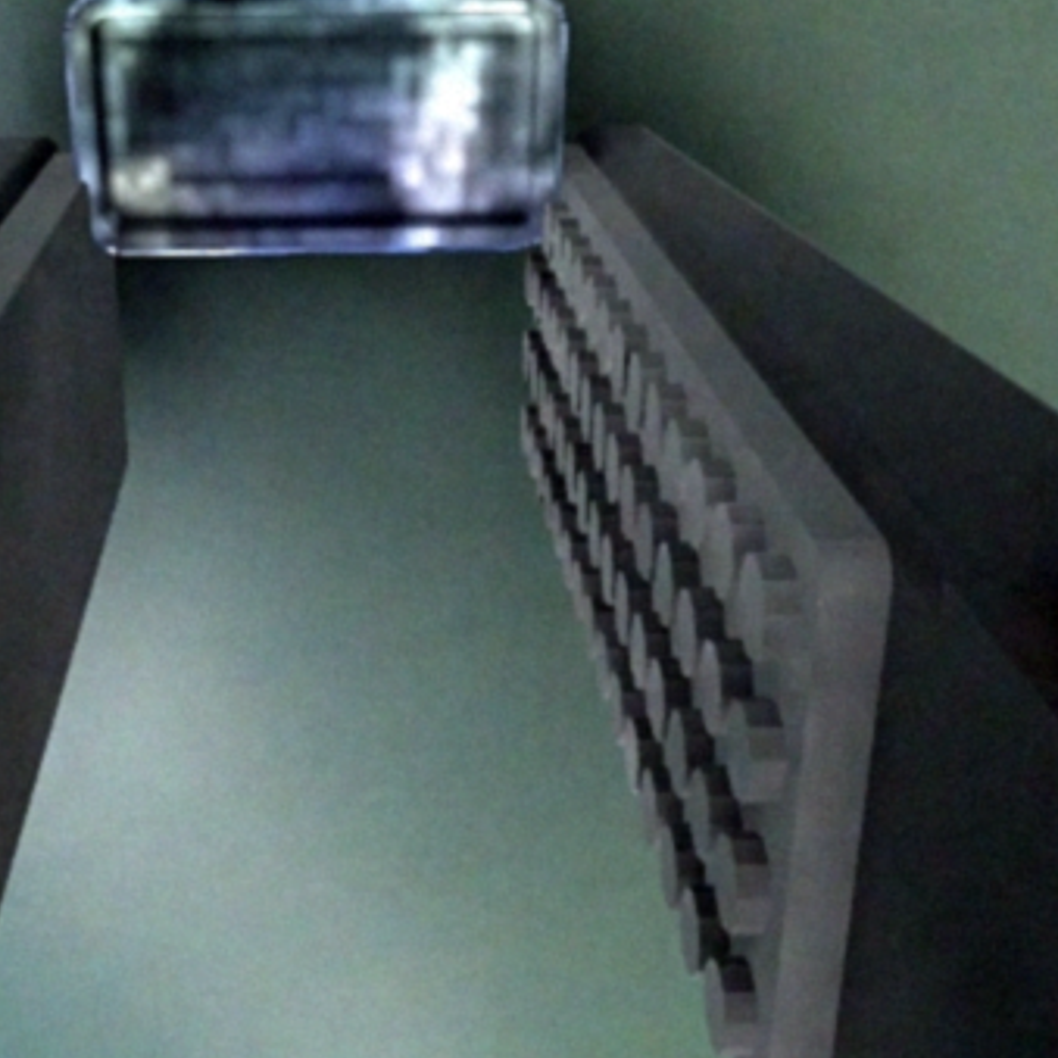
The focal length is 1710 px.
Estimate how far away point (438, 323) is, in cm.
11.7
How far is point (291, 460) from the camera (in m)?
0.120
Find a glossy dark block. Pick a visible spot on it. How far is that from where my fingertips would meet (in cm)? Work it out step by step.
Where the fingertips would meet: at (320, 316), depth ≈ 10.6 cm
Glossy dark block: at (260, 154), depth ≈ 9.5 cm
Forward = object depth − fingertip depth = 9.5 − 10.6 = -1.1 cm
Right of the fingertips ≈ -0.3 cm
Down from the fingertips ≈ -0.7 cm
Distance = √(forward² + right² + down²) = √((-1.1)² + (-0.3)² + (-0.7)²) = 1.3 cm
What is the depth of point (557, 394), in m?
0.094
